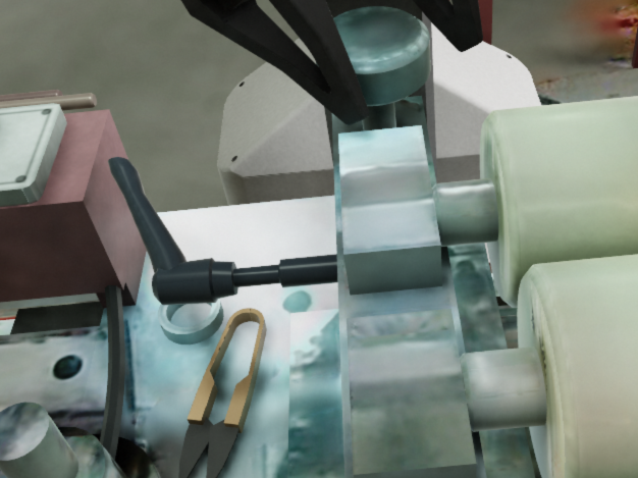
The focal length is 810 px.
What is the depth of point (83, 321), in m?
0.463
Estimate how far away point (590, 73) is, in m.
1.831
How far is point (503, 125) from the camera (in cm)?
25.9
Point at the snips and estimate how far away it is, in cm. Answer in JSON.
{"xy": [217, 440], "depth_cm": 37.1}
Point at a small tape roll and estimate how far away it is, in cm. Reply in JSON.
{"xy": [204, 328], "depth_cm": 41.4}
